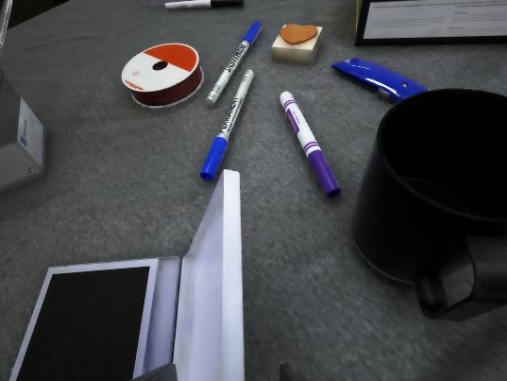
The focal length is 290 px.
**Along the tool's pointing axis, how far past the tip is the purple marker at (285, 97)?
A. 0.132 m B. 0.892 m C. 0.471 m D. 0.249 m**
D

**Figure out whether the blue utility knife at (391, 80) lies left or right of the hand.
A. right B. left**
A

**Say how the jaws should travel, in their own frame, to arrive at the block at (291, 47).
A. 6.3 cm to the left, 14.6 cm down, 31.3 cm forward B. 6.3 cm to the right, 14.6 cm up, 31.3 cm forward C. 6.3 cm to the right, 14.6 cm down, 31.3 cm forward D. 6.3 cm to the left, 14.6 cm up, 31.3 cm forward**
B

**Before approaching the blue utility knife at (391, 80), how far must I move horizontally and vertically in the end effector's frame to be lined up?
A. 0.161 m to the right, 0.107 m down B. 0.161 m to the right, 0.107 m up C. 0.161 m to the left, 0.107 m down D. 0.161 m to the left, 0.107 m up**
B

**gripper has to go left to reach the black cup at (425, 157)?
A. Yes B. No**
B

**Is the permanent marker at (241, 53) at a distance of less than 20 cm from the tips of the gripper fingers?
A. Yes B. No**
B

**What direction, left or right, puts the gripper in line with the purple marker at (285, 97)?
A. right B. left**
A

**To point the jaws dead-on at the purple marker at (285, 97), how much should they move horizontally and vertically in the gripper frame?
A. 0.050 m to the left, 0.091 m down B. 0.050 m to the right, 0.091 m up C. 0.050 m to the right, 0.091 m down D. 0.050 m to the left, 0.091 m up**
B

